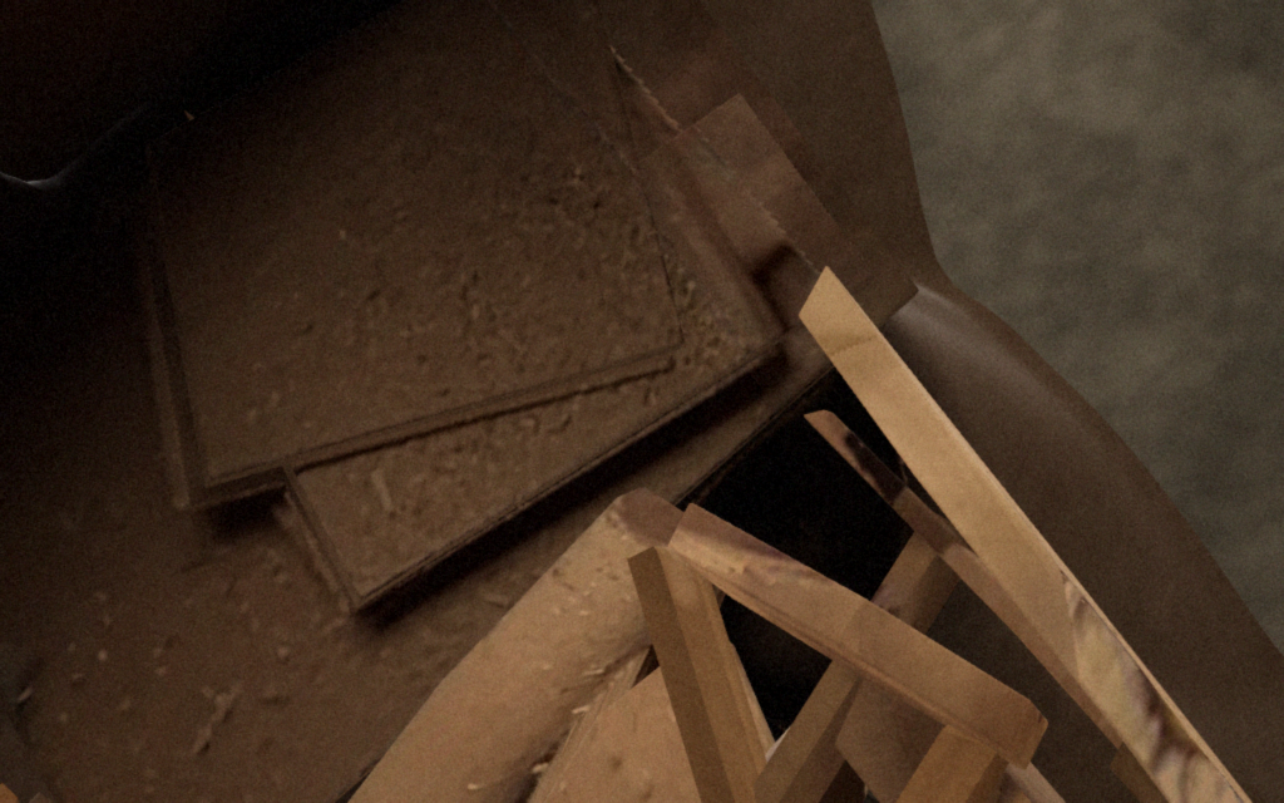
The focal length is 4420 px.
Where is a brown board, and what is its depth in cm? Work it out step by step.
Position in the image: (376, 225)
Edge pixels: (169, 283), (635, 147)
Apparent size = √((635 − 169)² + (283 − 147)²) = 485 px
Physical size ≈ 23.2 cm
Distance = focal length × physical size ÷ apparent size = 4420 × 23.2 ÷ 485 = 211.4 cm
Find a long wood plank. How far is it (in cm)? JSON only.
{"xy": [920, 437], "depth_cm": 161.9}
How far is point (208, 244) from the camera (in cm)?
207.0
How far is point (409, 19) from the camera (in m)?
2.125
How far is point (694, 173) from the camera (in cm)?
211.9
